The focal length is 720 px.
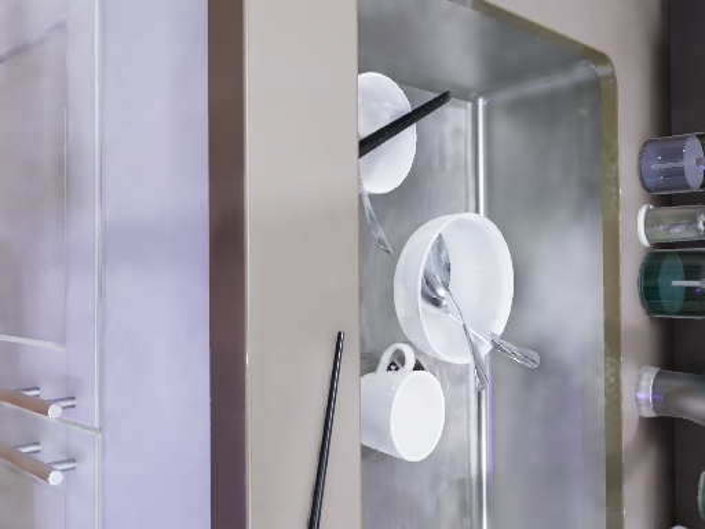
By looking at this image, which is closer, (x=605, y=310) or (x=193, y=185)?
(x=193, y=185)

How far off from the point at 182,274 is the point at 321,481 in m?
0.166

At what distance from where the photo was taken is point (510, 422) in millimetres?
875

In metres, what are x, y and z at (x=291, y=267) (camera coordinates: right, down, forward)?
(-0.038, 0.002, 0.451)

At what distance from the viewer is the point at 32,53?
2.298ft

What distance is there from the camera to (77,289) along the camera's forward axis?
60.8cm

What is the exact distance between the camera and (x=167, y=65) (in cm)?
51.1

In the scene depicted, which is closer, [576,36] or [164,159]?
[164,159]

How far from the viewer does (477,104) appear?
0.897m

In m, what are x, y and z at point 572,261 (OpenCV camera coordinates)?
(0.250, -0.004, 0.822)

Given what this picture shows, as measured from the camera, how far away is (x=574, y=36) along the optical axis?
2.316ft

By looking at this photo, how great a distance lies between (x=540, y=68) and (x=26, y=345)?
610mm

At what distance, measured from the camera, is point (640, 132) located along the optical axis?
2.650 feet

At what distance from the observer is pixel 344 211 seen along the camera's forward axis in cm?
48.4

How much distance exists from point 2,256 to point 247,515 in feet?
1.555

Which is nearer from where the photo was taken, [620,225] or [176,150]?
[176,150]

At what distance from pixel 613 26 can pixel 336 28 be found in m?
0.413
